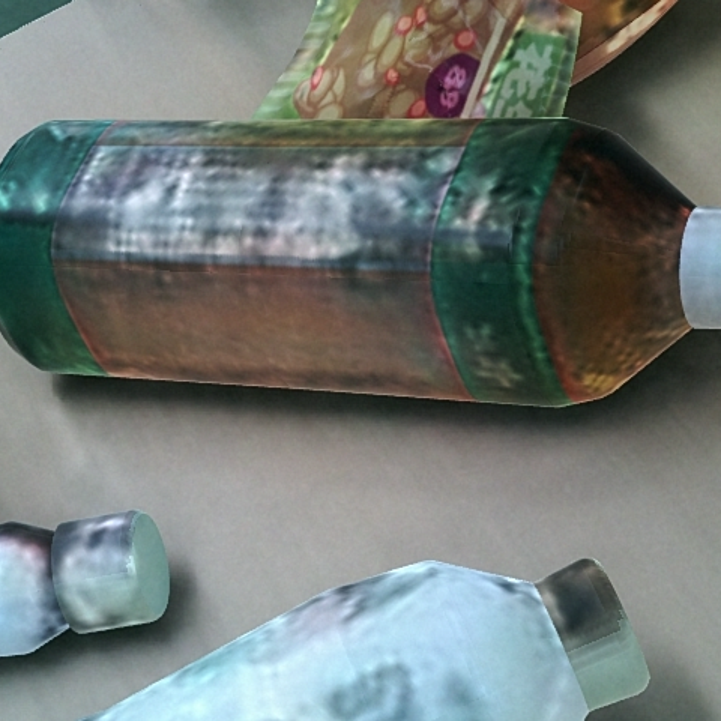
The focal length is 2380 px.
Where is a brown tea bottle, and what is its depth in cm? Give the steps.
Location: (99, 245)
Edges: (331, 119), (331, 390)
Size in pixels = 390 - 119 = 271 px
True size ≈ 7.1 cm
Depth = focal length * true size / size in pixels = 2380 * 7.1 / 271 = 62.4 cm
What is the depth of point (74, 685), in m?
0.599
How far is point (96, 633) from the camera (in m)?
0.609
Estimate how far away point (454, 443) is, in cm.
61.8
